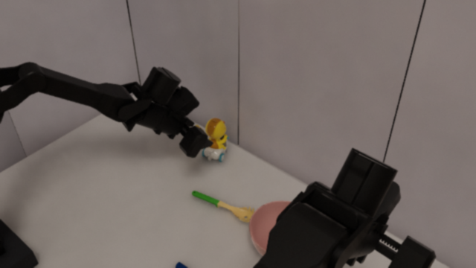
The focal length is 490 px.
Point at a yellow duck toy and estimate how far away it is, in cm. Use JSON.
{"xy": [213, 129], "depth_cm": 123.3}
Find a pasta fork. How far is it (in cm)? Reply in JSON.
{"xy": [239, 211], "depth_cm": 115.7}
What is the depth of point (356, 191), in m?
0.524
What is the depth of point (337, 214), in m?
0.523
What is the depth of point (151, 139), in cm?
136.8
